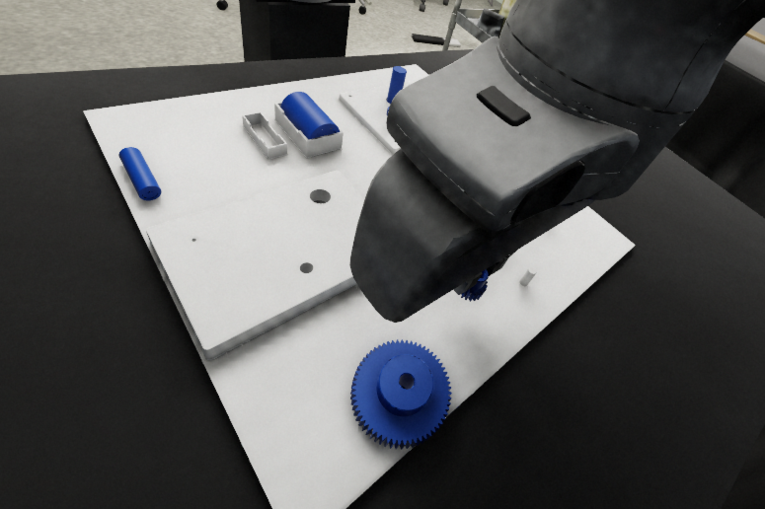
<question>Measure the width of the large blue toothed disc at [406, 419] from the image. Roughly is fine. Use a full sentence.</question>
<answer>A gripper closing on the large blue toothed disc at [406, 419] needs an opening of about 6 centimeters.</answer>
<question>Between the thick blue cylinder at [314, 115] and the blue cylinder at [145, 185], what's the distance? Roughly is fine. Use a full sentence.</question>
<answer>The distance separating the thick blue cylinder at [314, 115] and the blue cylinder at [145, 185] is roughly 15 centimeters.</answer>
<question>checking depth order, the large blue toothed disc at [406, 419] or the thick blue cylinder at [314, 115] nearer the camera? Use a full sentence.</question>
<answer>Weighing the large blue toothed disc at [406, 419] against the thick blue cylinder at [314, 115] for camera distance, the nearer is the large blue toothed disc.</answer>
